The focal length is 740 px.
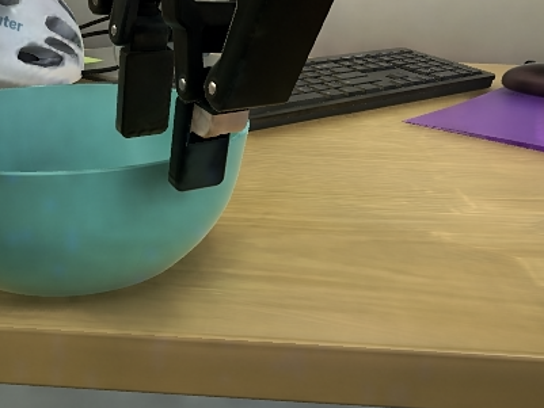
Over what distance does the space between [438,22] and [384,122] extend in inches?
14.87

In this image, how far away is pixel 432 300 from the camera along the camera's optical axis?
0.337m

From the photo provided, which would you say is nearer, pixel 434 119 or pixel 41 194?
pixel 41 194

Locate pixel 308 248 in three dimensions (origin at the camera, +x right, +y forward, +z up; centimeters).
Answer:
(1.9, 38.8, -2.3)

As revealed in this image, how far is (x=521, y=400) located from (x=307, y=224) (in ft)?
0.523

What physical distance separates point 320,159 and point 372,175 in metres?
0.049

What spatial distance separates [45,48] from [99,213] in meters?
0.465

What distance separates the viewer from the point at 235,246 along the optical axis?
39.0cm

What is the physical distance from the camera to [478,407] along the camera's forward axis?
0.304m

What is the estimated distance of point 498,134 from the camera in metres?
0.601

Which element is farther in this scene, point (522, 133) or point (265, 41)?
point (522, 133)

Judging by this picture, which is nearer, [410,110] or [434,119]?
[434,119]

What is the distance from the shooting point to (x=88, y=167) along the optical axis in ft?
1.435

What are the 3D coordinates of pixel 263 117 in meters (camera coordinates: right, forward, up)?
(-0.007, 0.603, 0.071)

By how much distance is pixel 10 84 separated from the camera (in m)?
0.680

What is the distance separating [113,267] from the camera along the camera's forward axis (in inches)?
12.40

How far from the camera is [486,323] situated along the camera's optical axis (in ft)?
1.044
